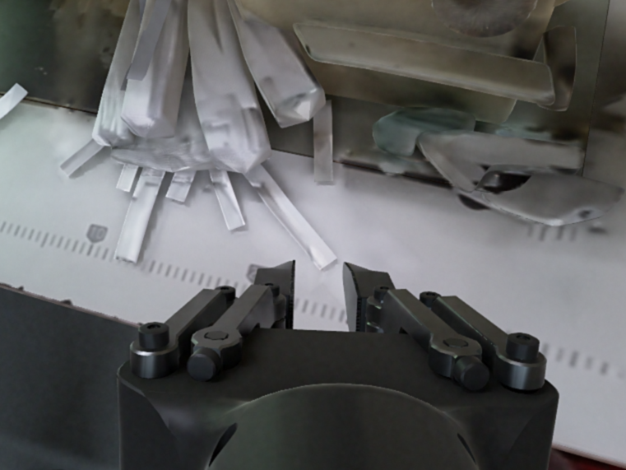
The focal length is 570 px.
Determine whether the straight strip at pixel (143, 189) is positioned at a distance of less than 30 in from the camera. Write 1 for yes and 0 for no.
1

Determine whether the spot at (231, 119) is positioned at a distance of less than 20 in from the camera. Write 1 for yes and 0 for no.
1

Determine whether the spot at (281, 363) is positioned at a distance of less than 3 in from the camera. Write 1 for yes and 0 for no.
0

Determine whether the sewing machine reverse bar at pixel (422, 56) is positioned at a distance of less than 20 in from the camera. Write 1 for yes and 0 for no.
1

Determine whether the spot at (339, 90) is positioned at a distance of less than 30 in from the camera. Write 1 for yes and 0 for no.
1

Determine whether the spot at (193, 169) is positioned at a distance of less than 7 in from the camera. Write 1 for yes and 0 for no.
0

